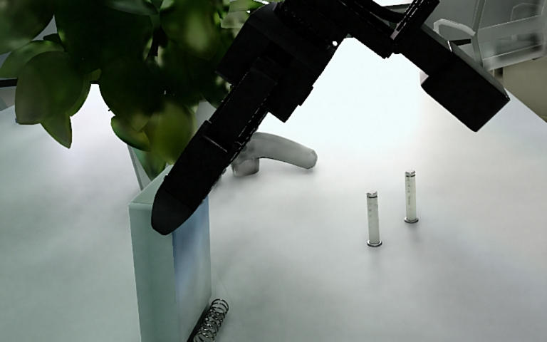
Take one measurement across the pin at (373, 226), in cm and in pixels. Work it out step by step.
Real size ≈ 5.9 cm
Edge pixels: (373, 190), (374, 247)
Apparent size = √((374 − 373)² + (247 − 190)²) = 57 px
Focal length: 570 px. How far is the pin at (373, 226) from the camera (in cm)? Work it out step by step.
Distance from the camera = focal length × real size ÷ apparent size = 570 × 5.9 ÷ 57 = 59.0 cm
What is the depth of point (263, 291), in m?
0.520
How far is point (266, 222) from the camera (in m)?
0.657
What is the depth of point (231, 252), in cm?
59.7
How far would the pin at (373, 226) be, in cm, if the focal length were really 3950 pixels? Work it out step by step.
Distance from the camera = focal length × real size ÷ apparent size = 3950 × 5.9 ÷ 57 = 408.9 cm
